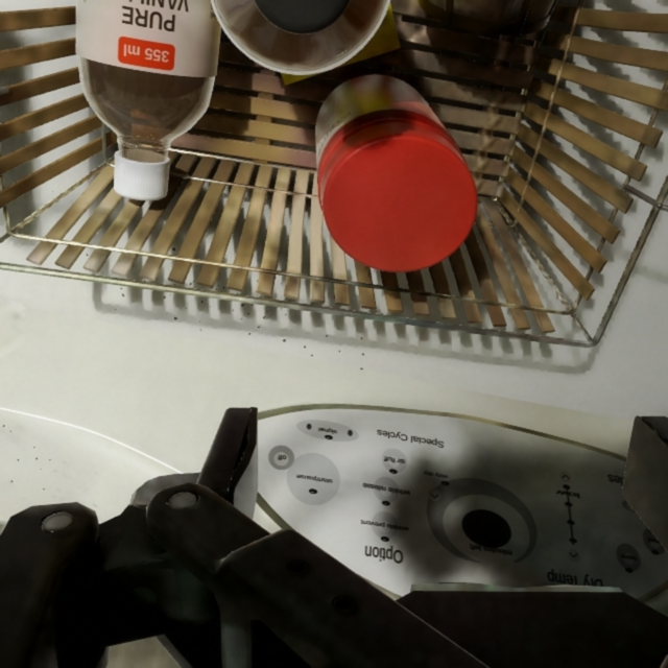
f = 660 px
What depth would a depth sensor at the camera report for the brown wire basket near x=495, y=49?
about 36.3 cm
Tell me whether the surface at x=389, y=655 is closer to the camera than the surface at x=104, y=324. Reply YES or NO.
YES
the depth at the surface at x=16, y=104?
about 37.5 cm
